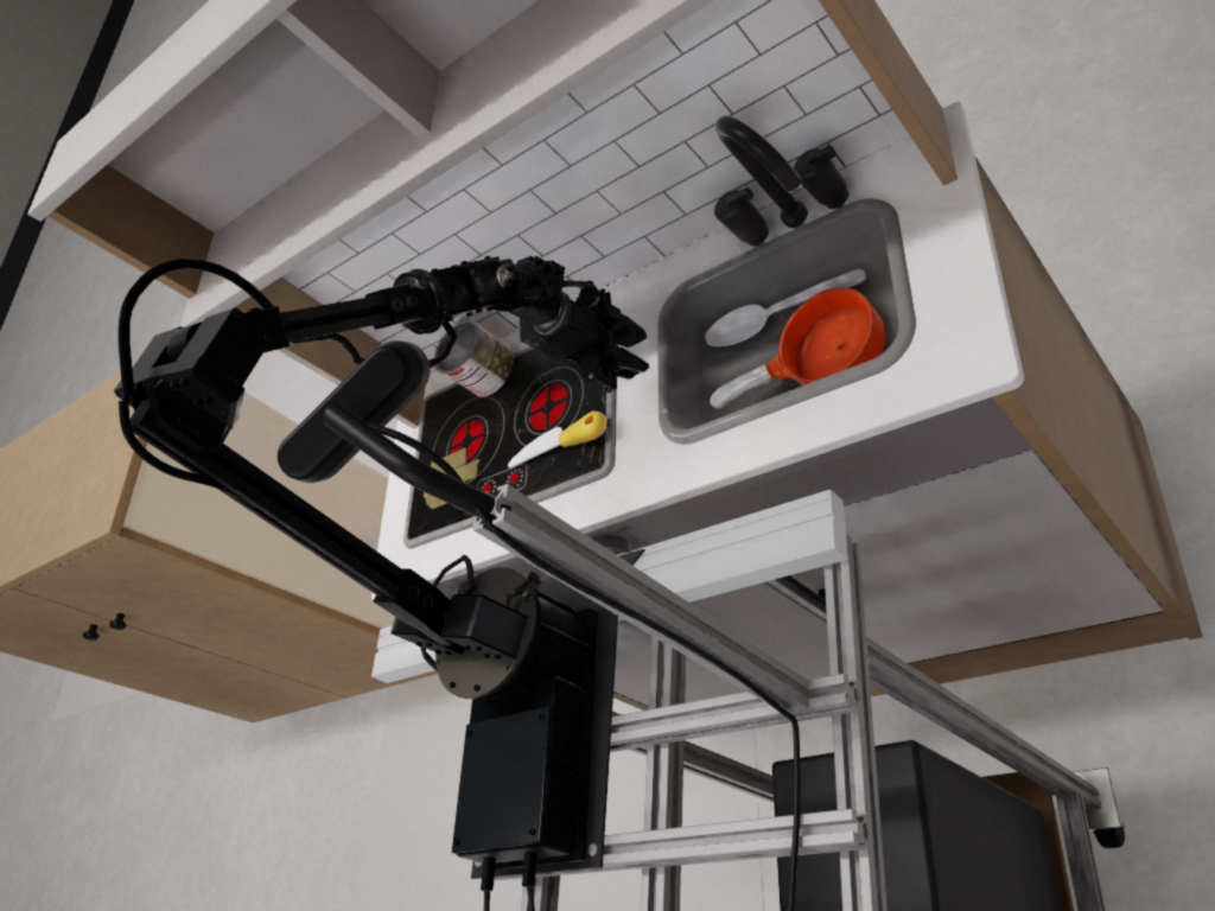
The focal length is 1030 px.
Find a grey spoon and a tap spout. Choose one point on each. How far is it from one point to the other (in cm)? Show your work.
Grey spoon: pixel (750, 319), depth ≈ 96.7 cm
Tap spout: pixel (775, 186), depth ≈ 89.2 cm
Gap across the image ≈ 10.6 cm
Depth gap = 96.7 - 89.2 = 7.5 cm
Total distance = sqrt(gap across the image^2 + depth gap^2) = sqrt(10.6^2 + 7.5^2) = 13.0 cm
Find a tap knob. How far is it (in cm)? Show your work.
Location: (737, 206)
Edge pixels: (723, 194), (762, 233)
Size in pixels = sqrt((762 - 723)^2 + (233 - 194)^2) = 55 px
Real size ≈ 5.0 cm
Distance from the camera = focal length * real size / size in pixels = 1030 * 5.0 / 55 = 93.6 cm
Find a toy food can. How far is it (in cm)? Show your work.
Location: (468, 364)
Edge pixels: (460, 385), (491, 333)
Size in pixels = sqrt((491 - 460)^2 + (385 - 333)^2) = 61 px
Real size ≈ 6.3 cm
Distance from the camera = focal length * real size / size in pixels = 1030 * 6.3 / 61 = 106.4 cm
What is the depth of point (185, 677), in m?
1.837
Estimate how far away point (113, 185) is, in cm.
93.8
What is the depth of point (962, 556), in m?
0.972
